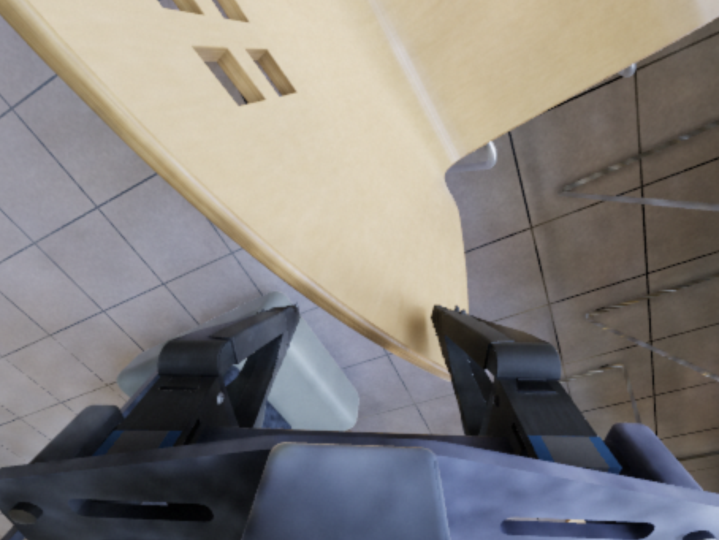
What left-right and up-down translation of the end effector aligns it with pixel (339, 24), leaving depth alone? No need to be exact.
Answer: 3 cm left, 17 cm up
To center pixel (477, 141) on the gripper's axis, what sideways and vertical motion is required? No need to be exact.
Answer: 15 cm right, 6 cm up
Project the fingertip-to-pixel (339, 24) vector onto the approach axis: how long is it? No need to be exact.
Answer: Around 24 cm
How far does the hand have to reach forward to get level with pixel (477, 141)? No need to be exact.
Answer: Around 36 cm
